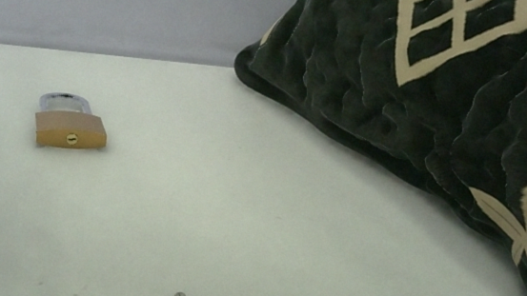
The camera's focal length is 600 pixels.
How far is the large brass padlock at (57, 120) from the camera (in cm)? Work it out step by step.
Real span ≈ 5.8 cm
Endpoints: (34, 120), (101, 120)
Span in pixels = 101 - 34 = 67 px
Distance from the camera = focal length × real span / span in pixels = 600 × 5.8 / 67 = 51.9 cm
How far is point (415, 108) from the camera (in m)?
0.472
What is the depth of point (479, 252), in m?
0.443
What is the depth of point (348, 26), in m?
0.556
